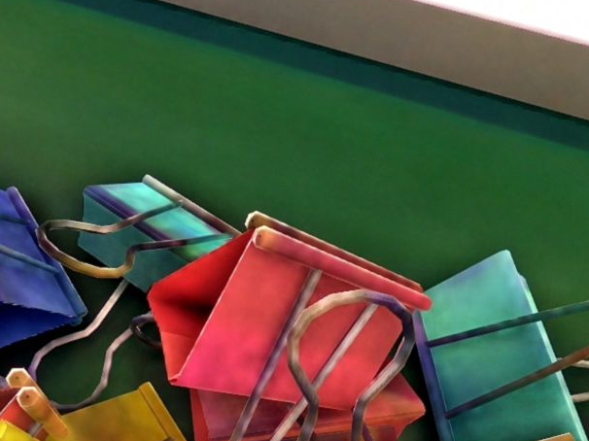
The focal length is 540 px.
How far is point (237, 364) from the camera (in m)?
0.081
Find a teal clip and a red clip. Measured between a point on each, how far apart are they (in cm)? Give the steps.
Teal clip: pixel (129, 237), depth: about 12.4 cm
Red clip: pixel (211, 325), depth: about 7.5 cm
Difference in the image plane: about 2.4 cm
Depth difference = 12.4 - 7.5 = 4.9 cm
Distance = sqrt(difference in the image plane^2 + depth difference^2) = sqrt(2.4^2 + 4.9^2) = 5.5 cm
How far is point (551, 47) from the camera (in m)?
0.163
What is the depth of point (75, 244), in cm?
14.0
